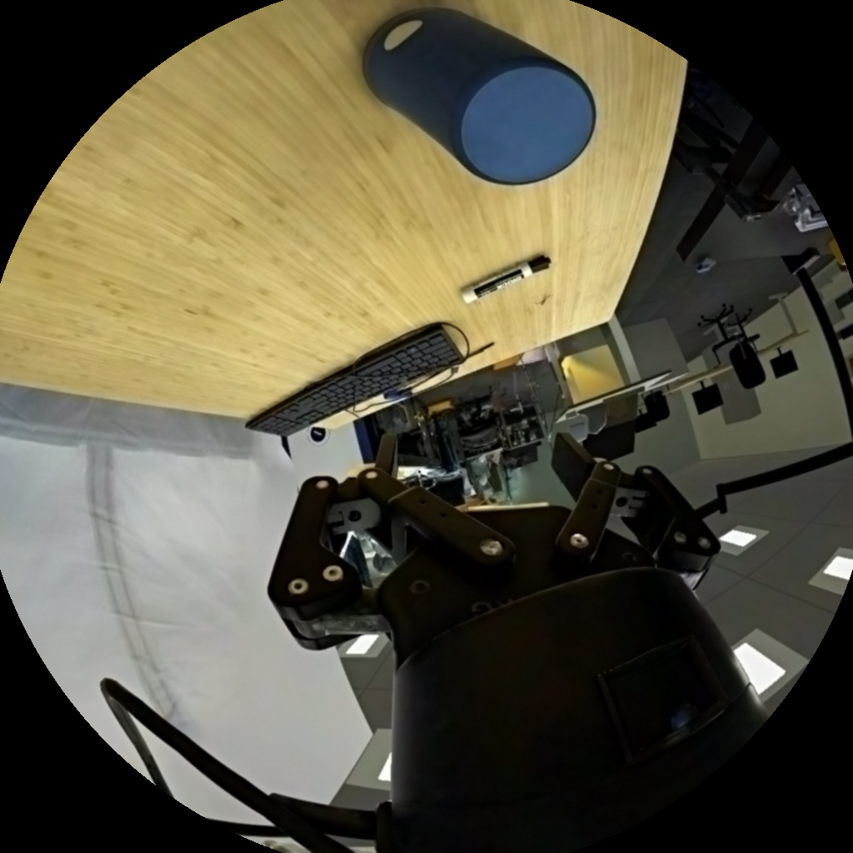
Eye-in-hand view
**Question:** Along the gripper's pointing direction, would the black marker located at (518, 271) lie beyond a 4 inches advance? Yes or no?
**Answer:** yes

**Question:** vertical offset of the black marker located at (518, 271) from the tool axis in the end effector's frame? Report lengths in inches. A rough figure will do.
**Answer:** 5 up

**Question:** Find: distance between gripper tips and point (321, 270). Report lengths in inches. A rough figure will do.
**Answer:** 9

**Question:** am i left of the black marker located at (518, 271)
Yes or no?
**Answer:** yes

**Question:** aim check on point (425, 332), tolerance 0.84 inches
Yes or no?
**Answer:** no

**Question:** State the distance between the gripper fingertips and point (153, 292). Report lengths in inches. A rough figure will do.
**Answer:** 12

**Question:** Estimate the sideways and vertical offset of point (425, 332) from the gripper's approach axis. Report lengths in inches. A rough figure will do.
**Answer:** 1 left and 1 up

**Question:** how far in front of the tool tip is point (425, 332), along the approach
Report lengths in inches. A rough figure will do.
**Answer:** 12

